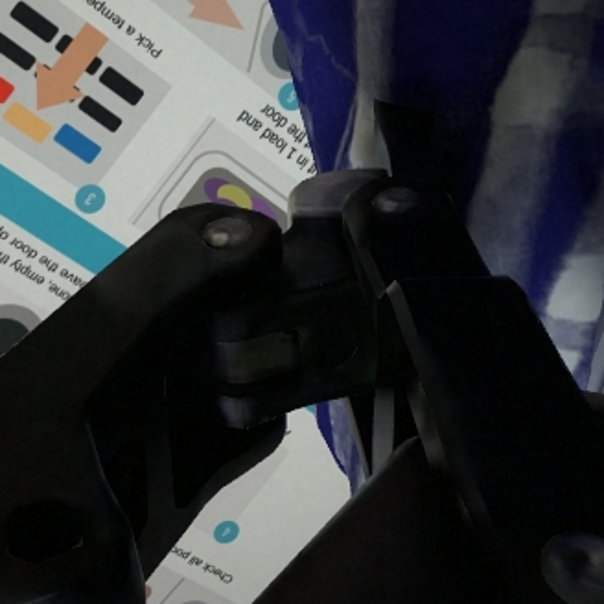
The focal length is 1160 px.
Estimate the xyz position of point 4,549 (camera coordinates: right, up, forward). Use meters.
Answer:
(-0.021, -0.017, 0.083)

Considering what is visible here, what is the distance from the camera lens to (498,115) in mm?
149

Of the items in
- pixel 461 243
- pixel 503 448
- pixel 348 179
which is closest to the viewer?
pixel 503 448

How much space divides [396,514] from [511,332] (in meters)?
0.018

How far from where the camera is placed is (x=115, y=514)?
0.279 ft

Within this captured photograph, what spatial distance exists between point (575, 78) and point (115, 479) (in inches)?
3.15

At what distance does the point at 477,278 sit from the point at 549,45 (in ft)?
0.182

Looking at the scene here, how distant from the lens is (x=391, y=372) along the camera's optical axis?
0.104m

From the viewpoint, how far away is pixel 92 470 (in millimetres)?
89

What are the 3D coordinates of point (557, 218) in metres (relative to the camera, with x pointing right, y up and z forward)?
(0.033, 0.011, 0.151)

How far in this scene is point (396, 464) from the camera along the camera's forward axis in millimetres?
95

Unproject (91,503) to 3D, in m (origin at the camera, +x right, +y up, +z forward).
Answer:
(-0.016, -0.015, 0.086)

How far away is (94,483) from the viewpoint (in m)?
0.088

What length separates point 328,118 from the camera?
177 mm

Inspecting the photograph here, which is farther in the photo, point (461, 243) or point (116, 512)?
point (461, 243)

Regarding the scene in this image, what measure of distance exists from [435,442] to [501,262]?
0.219 ft

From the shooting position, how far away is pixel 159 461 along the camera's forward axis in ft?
0.358

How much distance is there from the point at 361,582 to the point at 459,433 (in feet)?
0.042

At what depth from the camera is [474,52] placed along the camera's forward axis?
14.6 cm

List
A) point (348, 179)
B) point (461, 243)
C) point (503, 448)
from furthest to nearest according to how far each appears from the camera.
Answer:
point (348, 179)
point (461, 243)
point (503, 448)

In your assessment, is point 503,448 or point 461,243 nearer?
point 503,448
